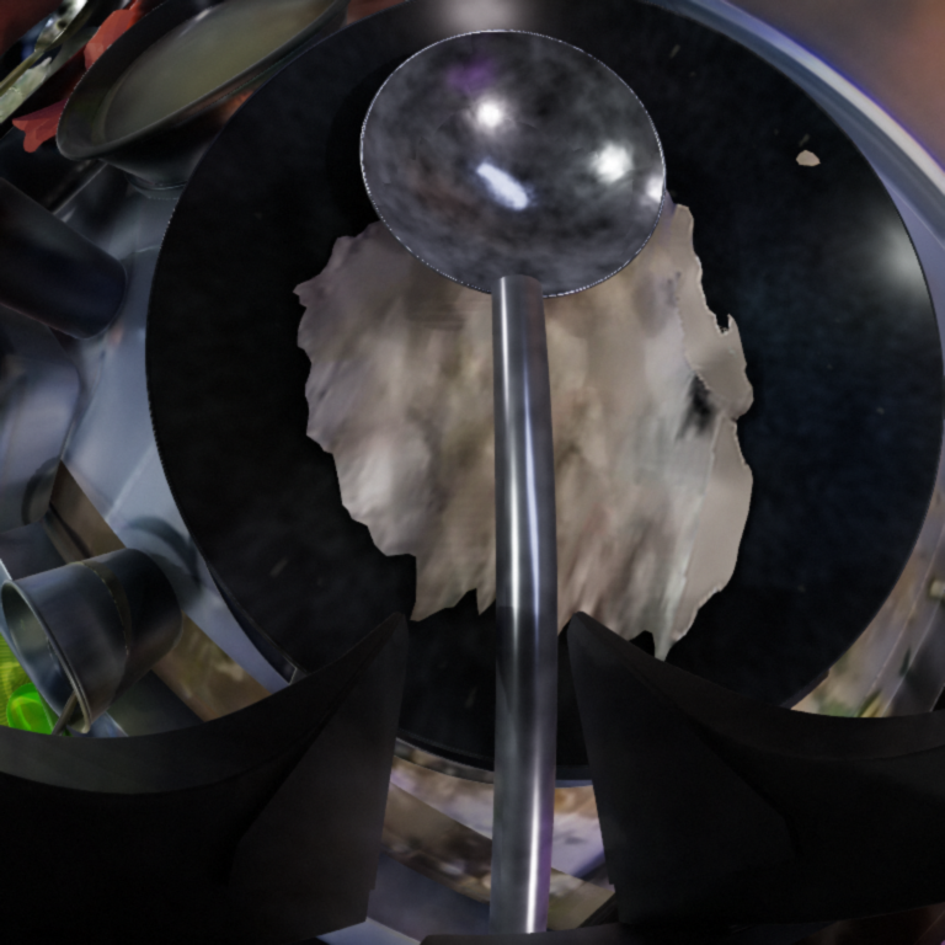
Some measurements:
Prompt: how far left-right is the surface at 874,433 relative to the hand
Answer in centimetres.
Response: Looks like 20 cm right.

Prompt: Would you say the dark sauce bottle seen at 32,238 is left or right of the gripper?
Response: Pretty sure it's left.

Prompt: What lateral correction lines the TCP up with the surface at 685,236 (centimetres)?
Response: Probably 10 cm right.

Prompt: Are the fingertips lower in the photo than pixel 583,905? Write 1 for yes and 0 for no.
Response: 0.

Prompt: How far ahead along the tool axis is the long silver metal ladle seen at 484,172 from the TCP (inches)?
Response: The long silver metal ladle seen at 484,172: 6 in.

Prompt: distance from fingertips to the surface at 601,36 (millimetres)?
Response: About 292 mm straight-line.

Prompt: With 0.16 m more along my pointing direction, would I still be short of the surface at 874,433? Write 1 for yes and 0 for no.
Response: 0

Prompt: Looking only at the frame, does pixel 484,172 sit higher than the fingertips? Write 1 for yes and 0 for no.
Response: 1.

